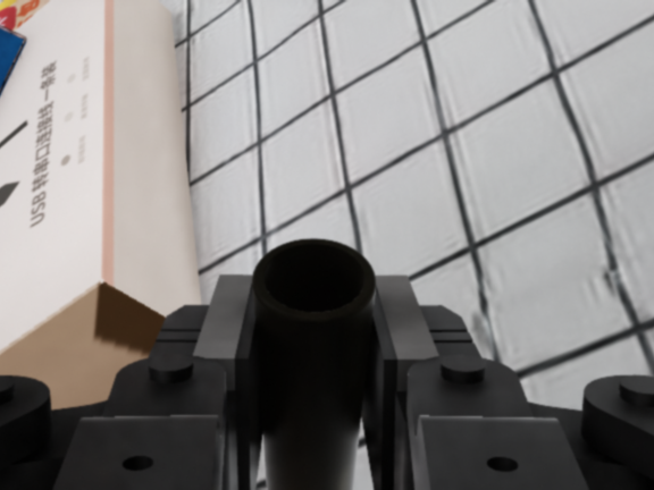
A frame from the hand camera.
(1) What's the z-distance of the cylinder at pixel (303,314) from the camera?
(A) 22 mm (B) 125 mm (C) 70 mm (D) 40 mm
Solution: (B) 125 mm
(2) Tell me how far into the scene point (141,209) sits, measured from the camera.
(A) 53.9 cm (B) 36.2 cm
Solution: (B) 36.2 cm
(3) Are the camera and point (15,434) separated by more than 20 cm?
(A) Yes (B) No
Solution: (B) No
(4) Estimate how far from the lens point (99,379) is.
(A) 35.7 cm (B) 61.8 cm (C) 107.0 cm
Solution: (A) 35.7 cm
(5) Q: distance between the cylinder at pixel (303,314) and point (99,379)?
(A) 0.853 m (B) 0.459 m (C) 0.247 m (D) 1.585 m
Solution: (C) 0.247 m
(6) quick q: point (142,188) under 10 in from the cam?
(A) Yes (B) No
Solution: (B) No
